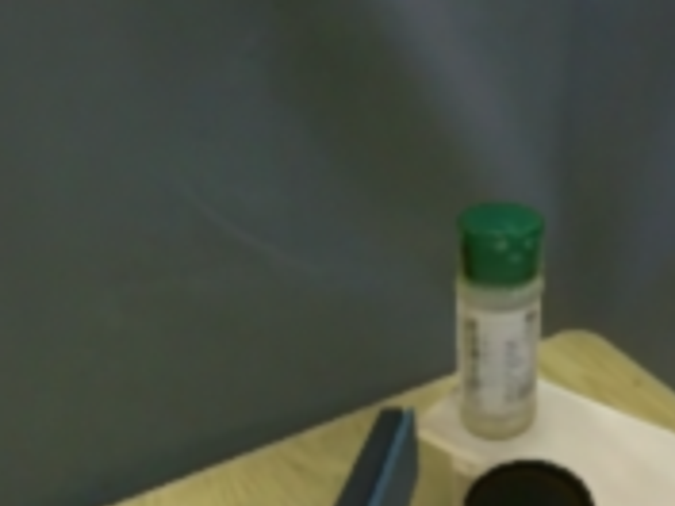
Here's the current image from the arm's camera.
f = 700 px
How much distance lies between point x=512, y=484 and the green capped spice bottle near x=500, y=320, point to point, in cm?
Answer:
The vector from point x=512, y=484 to the green capped spice bottle near x=500, y=320 has a length of 6.7 cm.
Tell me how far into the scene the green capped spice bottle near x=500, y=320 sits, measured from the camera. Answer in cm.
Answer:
The range from the camera to the green capped spice bottle near x=500, y=320 is 27.1 cm.
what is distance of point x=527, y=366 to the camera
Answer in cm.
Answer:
The range from the camera to point x=527, y=366 is 28.4 cm.
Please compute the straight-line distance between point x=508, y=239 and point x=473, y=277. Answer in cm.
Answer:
Going straight from point x=508, y=239 to point x=473, y=277 covers 2.2 cm.
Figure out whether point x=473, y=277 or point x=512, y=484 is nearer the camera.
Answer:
Comparing point x=512, y=484 and point x=473, y=277, the smaller distance from the camera belongs to point x=512, y=484.
